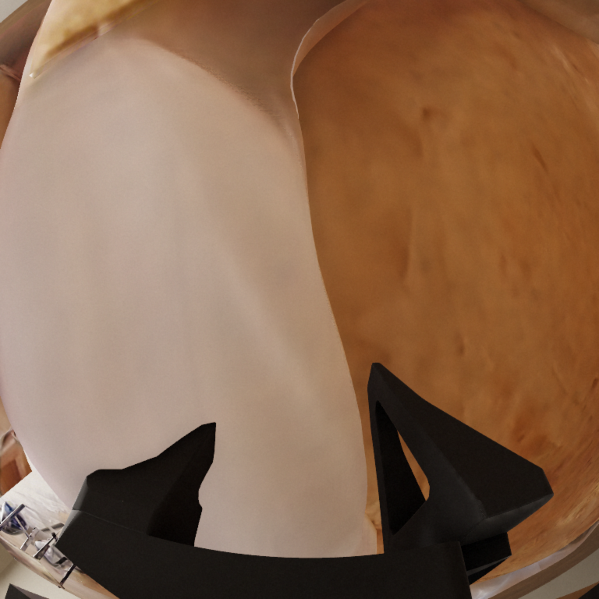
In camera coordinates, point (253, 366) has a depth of 7 centimeters.
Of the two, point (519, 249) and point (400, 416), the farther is point (519, 249).
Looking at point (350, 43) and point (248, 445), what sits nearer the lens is point (248, 445).
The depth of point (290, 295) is 8 centimeters.
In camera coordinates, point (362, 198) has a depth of 13 centimeters.
